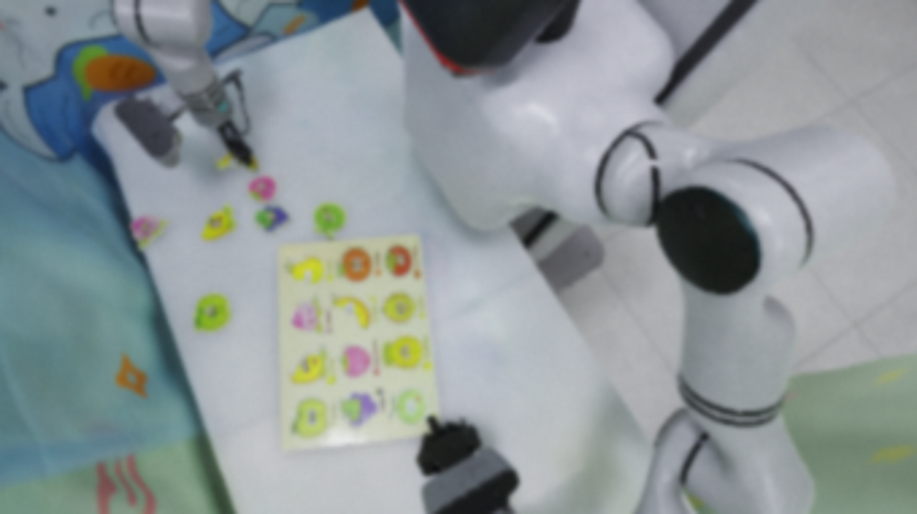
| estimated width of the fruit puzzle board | 224 millimeters. |
